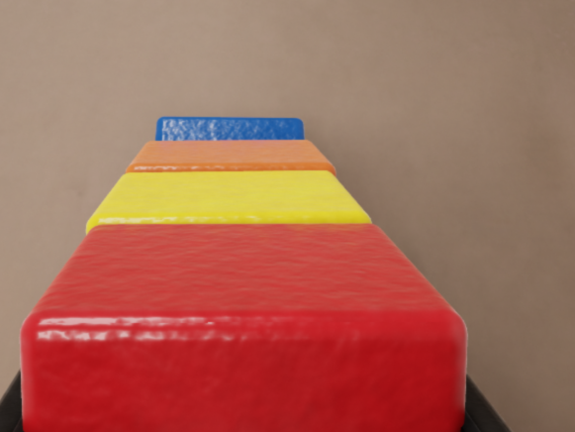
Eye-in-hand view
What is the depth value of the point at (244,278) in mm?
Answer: 100 millimetres
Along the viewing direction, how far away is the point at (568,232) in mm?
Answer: 306 millimetres
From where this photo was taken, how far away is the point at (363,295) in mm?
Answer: 94 millimetres
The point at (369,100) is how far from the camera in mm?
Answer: 335 millimetres
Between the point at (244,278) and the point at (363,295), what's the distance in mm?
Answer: 15 millimetres
